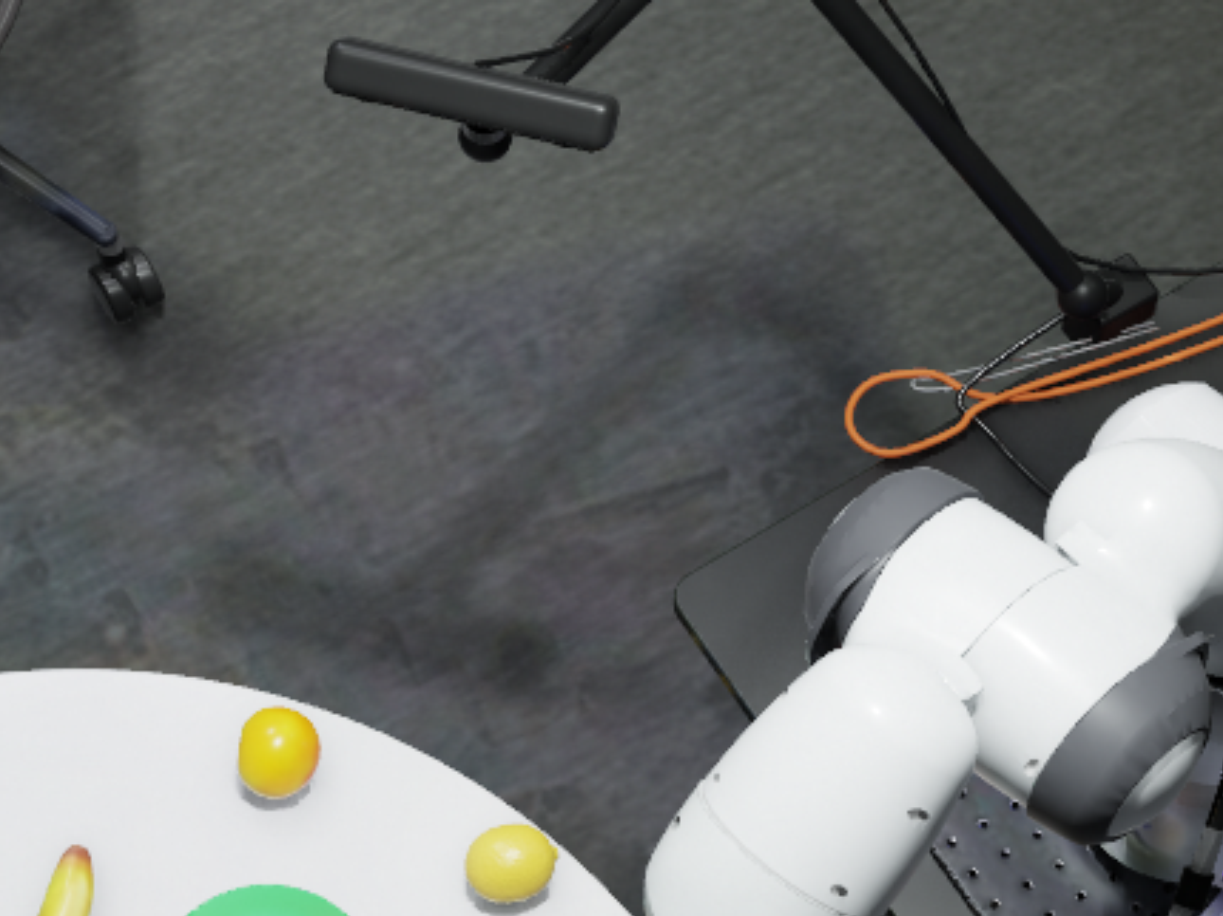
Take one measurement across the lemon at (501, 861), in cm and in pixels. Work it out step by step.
True size ≈ 6.3 cm
Edge pixels: (463, 861), (557, 861)
Size in pixels = 557 - 463 = 94 px
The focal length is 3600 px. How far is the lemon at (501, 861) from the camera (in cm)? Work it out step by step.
Distance = focal length * true size / size in pixels = 3600 * 6.3 / 94 = 241.3 cm
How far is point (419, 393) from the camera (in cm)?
341.8
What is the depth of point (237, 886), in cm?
247.1
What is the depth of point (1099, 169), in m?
3.44
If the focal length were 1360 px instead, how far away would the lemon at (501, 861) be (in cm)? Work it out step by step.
Distance = focal length * true size / size in pixels = 1360 * 6.3 / 94 = 91.1 cm
